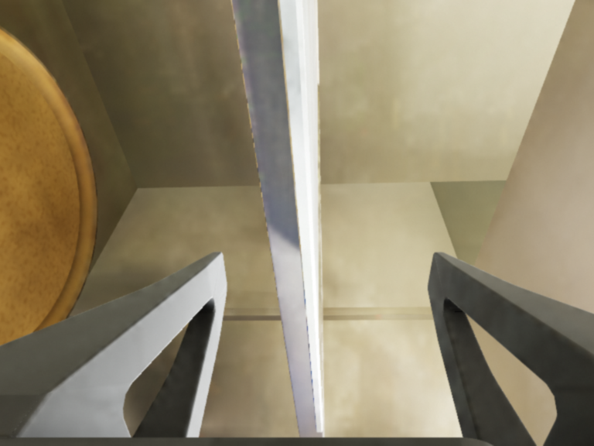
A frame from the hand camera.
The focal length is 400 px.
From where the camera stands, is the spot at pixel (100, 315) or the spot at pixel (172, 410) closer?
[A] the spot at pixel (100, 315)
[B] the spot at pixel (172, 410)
[A]
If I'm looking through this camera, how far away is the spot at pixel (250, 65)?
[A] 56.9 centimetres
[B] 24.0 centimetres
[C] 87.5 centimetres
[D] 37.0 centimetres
[B]
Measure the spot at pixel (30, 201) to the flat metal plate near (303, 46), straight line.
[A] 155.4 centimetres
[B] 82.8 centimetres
[B]
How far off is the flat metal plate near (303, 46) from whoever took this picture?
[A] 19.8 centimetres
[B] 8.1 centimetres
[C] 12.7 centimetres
[B]
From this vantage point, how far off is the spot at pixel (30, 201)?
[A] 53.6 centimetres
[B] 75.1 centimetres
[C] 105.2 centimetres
[B]
